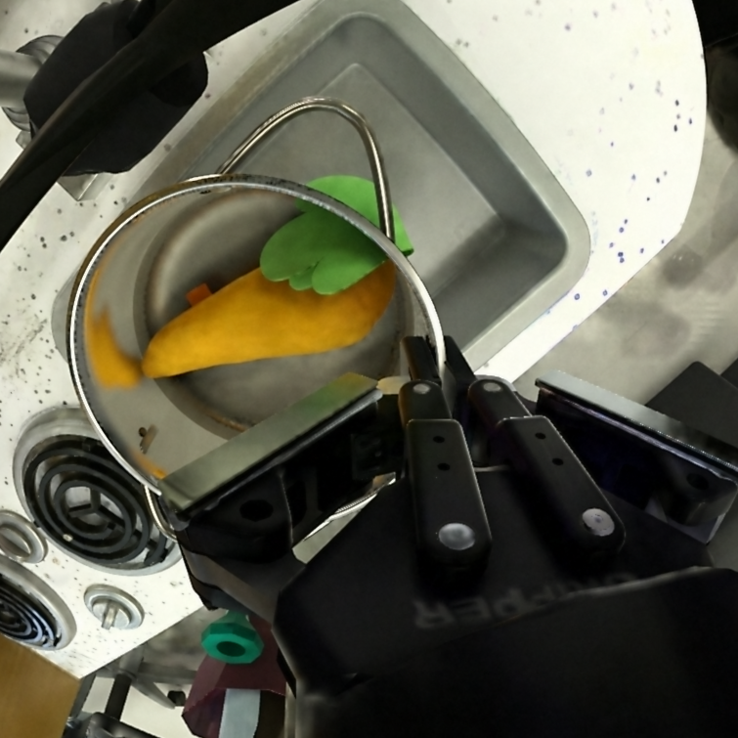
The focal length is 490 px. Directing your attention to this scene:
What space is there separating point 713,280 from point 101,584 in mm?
1132

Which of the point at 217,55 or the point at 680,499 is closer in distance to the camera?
the point at 680,499

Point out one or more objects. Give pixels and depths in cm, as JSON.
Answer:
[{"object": "green hourglass-shaped stand", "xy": [237, 647], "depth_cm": 93.5}, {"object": "carrot plush toy", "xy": [299, 300], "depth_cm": 16.0}]

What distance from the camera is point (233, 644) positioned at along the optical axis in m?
0.941

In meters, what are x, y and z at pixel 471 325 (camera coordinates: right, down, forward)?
(0.055, -0.023, 0.256)

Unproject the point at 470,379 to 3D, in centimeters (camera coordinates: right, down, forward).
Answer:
(2.9, 0.3, 13.6)

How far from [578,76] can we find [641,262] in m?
0.104

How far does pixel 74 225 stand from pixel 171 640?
140.0 centimetres

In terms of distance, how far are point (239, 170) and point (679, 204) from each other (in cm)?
25.4

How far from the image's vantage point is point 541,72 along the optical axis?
0.193 m

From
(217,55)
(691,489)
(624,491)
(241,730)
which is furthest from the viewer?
(241,730)

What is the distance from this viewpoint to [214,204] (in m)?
0.181

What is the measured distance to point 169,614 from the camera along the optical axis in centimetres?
33.0

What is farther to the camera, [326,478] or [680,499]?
[326,478]

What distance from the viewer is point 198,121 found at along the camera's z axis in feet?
0.630

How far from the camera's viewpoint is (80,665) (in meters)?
0.371

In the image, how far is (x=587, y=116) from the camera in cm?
20.3

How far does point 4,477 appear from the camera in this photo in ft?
0.884
